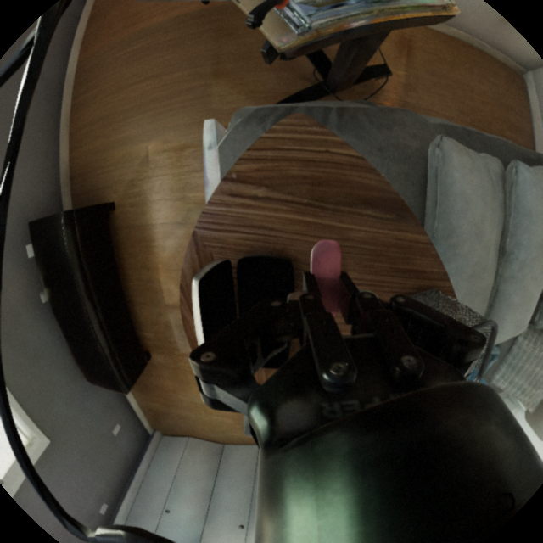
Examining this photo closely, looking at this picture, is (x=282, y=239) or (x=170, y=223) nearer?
(x=282, y=239)

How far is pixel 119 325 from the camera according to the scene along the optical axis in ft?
4.190

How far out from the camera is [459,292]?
0.557 metres

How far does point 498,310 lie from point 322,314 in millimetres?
902

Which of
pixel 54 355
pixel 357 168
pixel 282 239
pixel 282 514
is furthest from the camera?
pixel 54 355

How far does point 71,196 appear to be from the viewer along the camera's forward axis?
1.238 m

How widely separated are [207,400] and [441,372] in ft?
0.301

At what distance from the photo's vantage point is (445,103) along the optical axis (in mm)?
879

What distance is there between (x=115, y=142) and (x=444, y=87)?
204.2 centimetres

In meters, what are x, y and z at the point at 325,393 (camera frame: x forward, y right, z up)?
(0.066, 0.017, -0.038)

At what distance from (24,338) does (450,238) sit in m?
2.075

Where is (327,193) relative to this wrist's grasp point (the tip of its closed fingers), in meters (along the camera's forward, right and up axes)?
(0.058, 0.018, 0.087)

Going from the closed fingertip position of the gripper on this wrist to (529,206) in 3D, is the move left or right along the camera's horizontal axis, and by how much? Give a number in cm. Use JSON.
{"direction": "right", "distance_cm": 69.4}

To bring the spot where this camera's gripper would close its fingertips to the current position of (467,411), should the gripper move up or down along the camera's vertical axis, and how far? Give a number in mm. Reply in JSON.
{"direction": "down", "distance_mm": 16}

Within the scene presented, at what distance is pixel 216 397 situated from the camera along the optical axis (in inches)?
3.22

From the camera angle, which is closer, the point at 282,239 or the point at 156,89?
the point at 282,239

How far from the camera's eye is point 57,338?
1.110 metres

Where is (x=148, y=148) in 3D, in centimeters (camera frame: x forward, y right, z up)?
(111.8, -70.9, 71.4)

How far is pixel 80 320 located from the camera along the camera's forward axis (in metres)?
1.023

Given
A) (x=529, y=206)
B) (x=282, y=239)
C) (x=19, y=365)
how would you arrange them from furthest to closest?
1. (x=19, y=365)
2. (x=529, y=206)
3. (x=282, y=239)

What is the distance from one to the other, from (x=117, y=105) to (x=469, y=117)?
2207 millimetres

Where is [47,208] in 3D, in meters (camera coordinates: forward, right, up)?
(1.028, -1.481, 0.417)

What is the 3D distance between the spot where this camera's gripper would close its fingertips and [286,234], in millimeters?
96

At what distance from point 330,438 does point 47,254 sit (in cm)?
152.7

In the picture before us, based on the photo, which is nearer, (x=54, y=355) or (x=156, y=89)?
(x=156, y=89)

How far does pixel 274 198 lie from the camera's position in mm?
235

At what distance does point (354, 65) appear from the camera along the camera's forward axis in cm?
57.0
